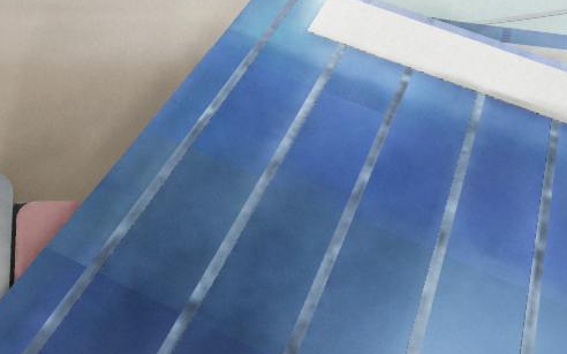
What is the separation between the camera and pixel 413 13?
122 mm

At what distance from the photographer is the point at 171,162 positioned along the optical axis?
8.9cm

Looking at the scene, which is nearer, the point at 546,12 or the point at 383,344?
the point at 383,344

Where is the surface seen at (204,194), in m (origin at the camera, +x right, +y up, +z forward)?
(-0.015, -0.003, 0.086)

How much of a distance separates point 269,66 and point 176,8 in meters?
0.081

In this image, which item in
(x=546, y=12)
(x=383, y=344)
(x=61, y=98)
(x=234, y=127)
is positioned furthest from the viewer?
(x=546, y=12)

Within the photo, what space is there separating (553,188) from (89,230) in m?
0.089

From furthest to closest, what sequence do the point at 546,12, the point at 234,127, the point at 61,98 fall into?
1. the point at 546,12
2. the point at 61,98
3. the point at 234,127

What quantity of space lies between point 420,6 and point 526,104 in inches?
3.11

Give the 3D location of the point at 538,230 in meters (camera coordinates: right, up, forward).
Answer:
(0.048, -0.010, 0.088)

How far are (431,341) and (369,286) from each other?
1.3 cm

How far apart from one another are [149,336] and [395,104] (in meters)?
0.068

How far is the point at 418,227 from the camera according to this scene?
0.284 ft

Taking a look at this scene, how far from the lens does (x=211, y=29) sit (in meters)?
0.165

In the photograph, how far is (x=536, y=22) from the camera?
0.167 meters

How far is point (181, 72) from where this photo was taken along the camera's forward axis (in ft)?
0.506

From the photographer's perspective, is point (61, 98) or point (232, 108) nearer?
point (232, 108)

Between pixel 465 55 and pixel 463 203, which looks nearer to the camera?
pixel 463 203

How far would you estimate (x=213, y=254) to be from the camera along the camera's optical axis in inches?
3.14

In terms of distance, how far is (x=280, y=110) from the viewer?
100 millimetres

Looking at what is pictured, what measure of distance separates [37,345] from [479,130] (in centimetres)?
9.2

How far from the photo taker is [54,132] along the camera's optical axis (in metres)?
0.141

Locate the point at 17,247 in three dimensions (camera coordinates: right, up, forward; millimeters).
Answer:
(-44, -12, 78)
